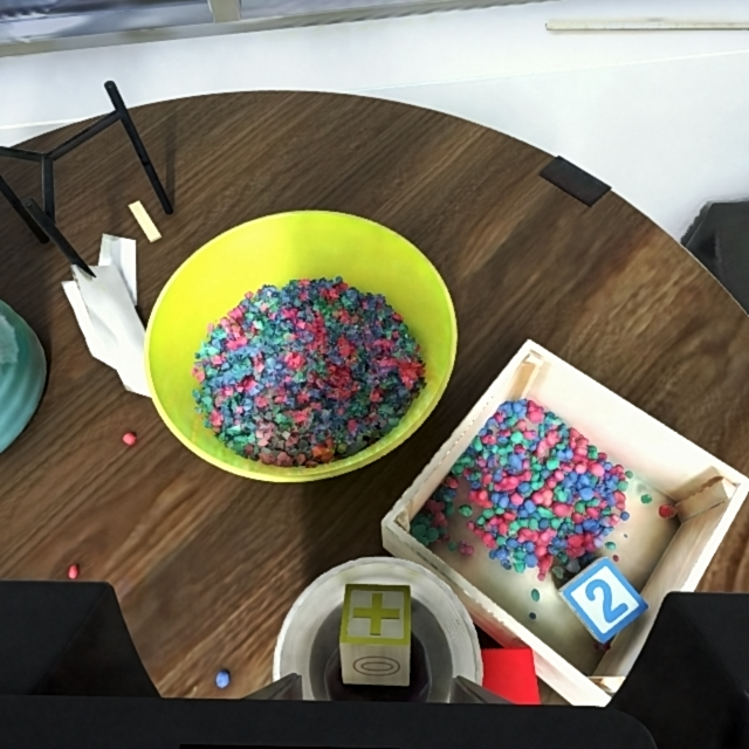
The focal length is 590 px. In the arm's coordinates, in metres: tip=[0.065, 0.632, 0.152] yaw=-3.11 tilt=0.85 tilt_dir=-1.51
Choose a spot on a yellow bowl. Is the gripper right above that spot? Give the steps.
Yellow bowl: pixel (236, 251)
Where the gripper would land: (383, 681)
Offset right in the image ≈ -0.094 m
Offset up in the image ≈ 0.239 m
Image right, in the arm's axes = (cos(yaw), sin(yaw)) = (cos(-3.11), sin(-3.11)) = (-1.000, -0.032)
Image up, in the arm's axes = (-sin(yaw), cos(yaw)) = (0.032, -1.000)
Move = offset right × image right + offset up × image up = -0.094 × (-1.000, -0.032) + 0.239 × (0.032, -1.000) = (0.102, -0.236) m
Target = tip + move = (0.065, 0.632) + (0.102, -0.236) = (0.167, 0.396) m
Length of the move = √(0.102² + (-0.236)²) = 0.257 m
Lined up (within 0.02 m)? 0.257 ≥ 0.02, so no
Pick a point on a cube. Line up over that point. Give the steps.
Cube: pixel (365, 617)
Where the gripper would land: (383, 681)
Offset right in the image ≈ -0.007 m
Offset up in the image ≈ 0.024 m
Image right, in the arm's axes = (cos(yaw), sin(yaw)) = (cos(-3.11), sin(-3.11)) = (-1.000, -0.032)
Image up, in the arm's axes = (-sin(yaw), cos(yaw)) = (0.032, -1.000)
Move = offset right × image right + offset up × image up = -0.007 × (-1.000, -0.032) + 0.024 × (0.032, -1.000) = (0.008, -0.024) m
Target = tip + move = (0.065, 0.632) + (0.008, -0.024) = (0.073, 0.608) m
Length of the move = √(0.008² + (-0.024)²) = 0.025 m
Lined up to begin with (within 0.02 m)? 0.025 ≥ 0.02, so no
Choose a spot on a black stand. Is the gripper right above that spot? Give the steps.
Black stand: pixel (29, 206)
Where the gripper would land: (383, 681)
Offset right in the image ≈ -0.193 m
Offset up in the image ≈ 0.227 m
Image right, in the arm's axes = (cos(yaw), sin(yaw)) = (cos(-3.11), sin(-3.11)) = (-1.000, -0.032)
Image up, in the arm's axes = (-sin(yaw), cos(yaw)) = (0.032, -1.000)
Move = offset right × image right + offset up × image up = -0.193 × (-1.000, -0.032) + 0.227 × (0.032, -1.000) = (0.200, -0.221) m
Target = tip + move = (0.065, 0.632) + (0.200, -0.221) = (0.265, 0.411) m
Length of the move = √(0.200² + (-0.221)²) = 0.298 m
Lined up (within 0.02 m)? 0.298 ≥ 0.02, so no
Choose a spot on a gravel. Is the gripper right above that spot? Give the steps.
Gravel: pixel (325, 391)
Where the gripper would land: (383, 681)
Offset right in the image ≈ -0.036 m
Offset up in the image ≈ 0.155 m
Image right, in the arm's axes = (cos(yaw), sin(yaw)) = (cos(-3.11), sin(-3.11)) = (-1.000, -0.032)
Image up, in the arm's axes = (-sin(yaw), cos(yaw)) = (0.032, -1.000)
Move = offset right × image right + offset up × image up = -0.036 × (-1.000, -0.032) + 0.155 × (0.032, -1.000) = (0.041, -0.154) m
Target = tip + move = (0.065, 0.632) + (0.041, -0.154) = (0.106, 0.478) m
Length of the move = √(0.041² + (-0.154)²) = 0.159 m
Lined up (within 0.02 m)? 0.159 ≥ 0.02, so no
